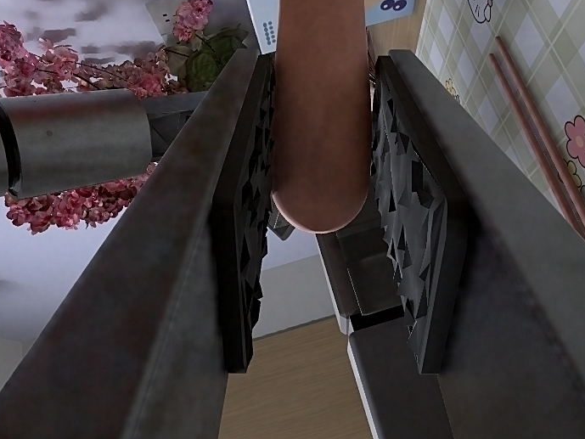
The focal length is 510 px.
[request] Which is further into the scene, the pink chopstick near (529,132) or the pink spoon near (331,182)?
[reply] The pink chopstick.
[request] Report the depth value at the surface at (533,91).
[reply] 432 millimeters.
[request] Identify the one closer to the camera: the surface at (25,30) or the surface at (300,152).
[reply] The surface at (300,152).
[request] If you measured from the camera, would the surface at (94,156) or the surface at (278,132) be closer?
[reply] The surface at (278,132).
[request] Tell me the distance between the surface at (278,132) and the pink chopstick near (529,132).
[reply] 429 millimeters.
